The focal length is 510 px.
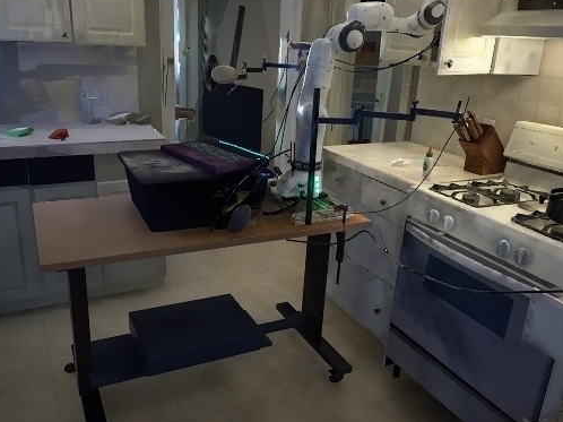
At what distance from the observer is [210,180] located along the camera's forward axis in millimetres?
1787

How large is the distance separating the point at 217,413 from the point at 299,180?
1020mm

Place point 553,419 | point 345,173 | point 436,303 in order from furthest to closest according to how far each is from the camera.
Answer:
1. point 345,173
2. point 436,303
3. point 553,419

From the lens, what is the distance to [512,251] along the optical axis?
1680 millimetres

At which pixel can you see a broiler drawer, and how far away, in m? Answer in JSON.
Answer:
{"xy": [444, 378], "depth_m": 2.005}

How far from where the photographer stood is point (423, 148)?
9.404 ft

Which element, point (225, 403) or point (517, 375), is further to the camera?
point (225, 403)

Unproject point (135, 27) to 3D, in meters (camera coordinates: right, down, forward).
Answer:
(-0.801, -1.002, 2.771)

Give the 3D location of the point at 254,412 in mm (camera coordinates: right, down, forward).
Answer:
(-111, 836, 2110)

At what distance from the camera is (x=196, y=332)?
210.5cm

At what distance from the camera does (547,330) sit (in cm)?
134.9

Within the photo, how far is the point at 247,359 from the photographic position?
245.1 cm

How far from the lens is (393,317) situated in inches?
89.06

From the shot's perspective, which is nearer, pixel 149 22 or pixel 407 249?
pixel 407 249

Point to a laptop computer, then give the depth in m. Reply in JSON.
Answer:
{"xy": [235, 118], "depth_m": 1.993}

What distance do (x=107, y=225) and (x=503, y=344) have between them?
1.45 m

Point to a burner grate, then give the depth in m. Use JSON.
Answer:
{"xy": [516, 220], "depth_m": 1.735}

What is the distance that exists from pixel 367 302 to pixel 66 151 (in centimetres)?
168.1

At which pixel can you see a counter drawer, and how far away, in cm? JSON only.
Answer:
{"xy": [331, 174], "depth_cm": 272.7}

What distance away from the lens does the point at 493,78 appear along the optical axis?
8.123ft

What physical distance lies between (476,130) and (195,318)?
1.49 metres
